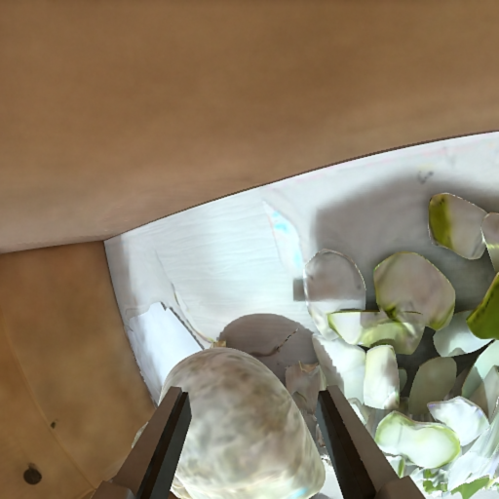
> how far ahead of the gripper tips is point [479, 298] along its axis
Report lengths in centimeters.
2.1 centimeters.
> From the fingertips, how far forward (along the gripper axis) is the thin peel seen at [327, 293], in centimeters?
6.5 centimeters.
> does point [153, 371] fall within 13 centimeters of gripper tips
Nope.
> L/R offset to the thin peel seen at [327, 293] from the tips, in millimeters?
Right by 44 millimeters.
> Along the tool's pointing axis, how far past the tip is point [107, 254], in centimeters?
20.5 centimeters.
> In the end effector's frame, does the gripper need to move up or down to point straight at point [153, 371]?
Down.
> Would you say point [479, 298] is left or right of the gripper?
Right.
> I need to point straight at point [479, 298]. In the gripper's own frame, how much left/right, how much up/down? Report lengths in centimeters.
Right by 12.7 centimeters, up by 2.5 centimeters.
